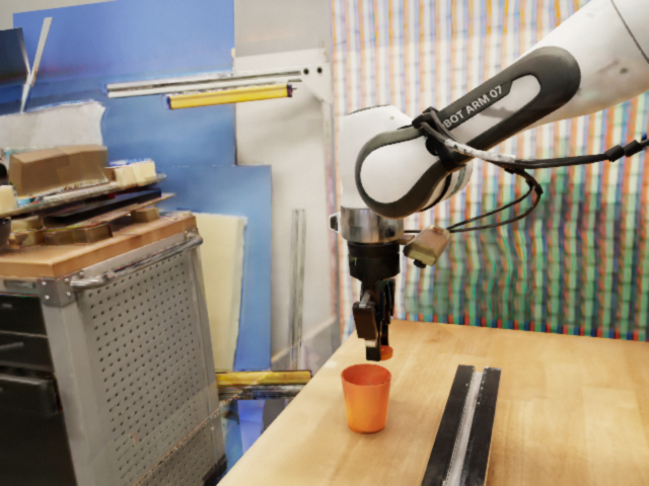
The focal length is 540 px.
A straight line from the long black slab at (473, 413) to the orange cup at (367, 403) would be 0.150 m long.
A straight line from the point at (388, 363) to the point at (310, 427) would be 0.250 m long.
A straight line from the point at (498, 106) to the point at (571, 403) would be 0.555 m long.
A straight line from the point at (508, 109) to the point at (567, 408) would be 0.541 m long.
The distance from the camera to the long black slab at (473, 413) is 0.767 m.
